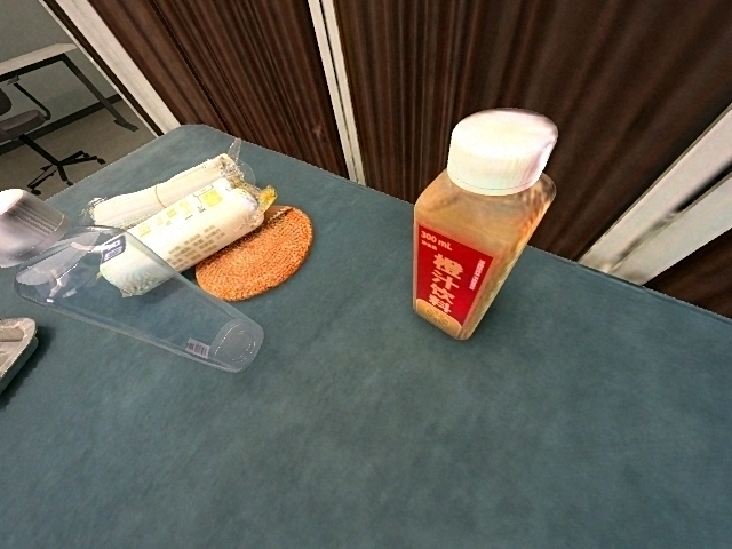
What depth does the camera see the orange juice bottle located at (470, 269) at?
1. 129mm
2. 629mm
3. 371mm
4. 219mm
1
How far away does the clear water bottle located at (110, 269) sit from the point where this was shot?
1. 118mm
2. 180mm
1
I want to know how far the point at (490, 398) is from the camera.
1. 182mm
2. 72mm
3. 46mm
4. 115mm
1
What's the depth to the point at (371, 260)?
1. 429mm
2. 274mm
2
